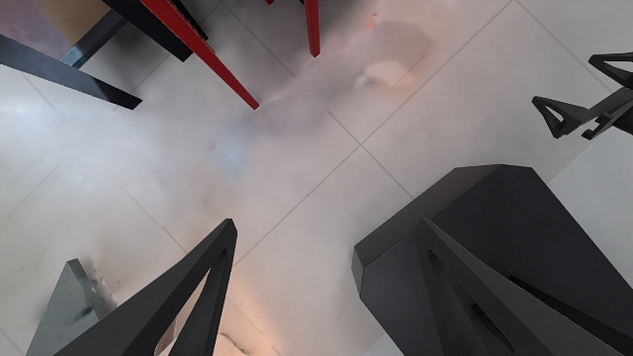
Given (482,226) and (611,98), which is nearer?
(611,98)

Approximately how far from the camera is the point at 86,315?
0.826 metres

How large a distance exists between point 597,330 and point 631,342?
1.54 inches

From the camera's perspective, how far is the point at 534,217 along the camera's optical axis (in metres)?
0.599

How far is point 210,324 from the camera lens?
95 millimetres

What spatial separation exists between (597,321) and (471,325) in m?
0.598

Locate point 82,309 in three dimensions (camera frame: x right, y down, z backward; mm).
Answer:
(-895, 501, -827)

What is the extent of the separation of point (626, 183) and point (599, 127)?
3.021ft

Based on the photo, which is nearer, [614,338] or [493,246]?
[614,338]

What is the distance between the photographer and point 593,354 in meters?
0.053

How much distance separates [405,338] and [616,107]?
65.8 cm

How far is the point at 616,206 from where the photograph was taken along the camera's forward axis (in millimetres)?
832

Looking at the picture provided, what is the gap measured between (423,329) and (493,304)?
709 mm

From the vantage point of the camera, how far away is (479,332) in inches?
23.77

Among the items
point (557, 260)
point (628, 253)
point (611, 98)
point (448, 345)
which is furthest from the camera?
point (628, 253)

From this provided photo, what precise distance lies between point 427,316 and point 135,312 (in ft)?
2.450

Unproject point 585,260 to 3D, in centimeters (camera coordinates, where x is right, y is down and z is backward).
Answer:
(73.6, 22.7, -59.3)

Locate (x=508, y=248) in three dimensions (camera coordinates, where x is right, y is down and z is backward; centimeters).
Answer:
(53.5, 19.7, -60.1)

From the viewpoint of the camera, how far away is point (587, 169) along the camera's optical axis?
837mm

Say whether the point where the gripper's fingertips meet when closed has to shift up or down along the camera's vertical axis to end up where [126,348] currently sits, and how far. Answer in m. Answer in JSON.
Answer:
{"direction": "down", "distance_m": 0.017}

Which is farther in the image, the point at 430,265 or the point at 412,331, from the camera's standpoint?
the point at 412,331

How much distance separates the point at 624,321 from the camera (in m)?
0.588

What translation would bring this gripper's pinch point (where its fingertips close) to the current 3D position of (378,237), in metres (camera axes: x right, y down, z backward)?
(0.205, 0.178, -0.616)

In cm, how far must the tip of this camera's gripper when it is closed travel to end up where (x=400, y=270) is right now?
59.6

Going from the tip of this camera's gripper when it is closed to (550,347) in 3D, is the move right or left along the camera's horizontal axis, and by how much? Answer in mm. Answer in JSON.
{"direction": "right", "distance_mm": 53}

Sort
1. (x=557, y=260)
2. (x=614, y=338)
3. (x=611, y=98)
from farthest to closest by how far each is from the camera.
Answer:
(x=557, y=260), (x=614, y=338), (x=611, y=98)

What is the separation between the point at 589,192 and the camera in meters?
0.837
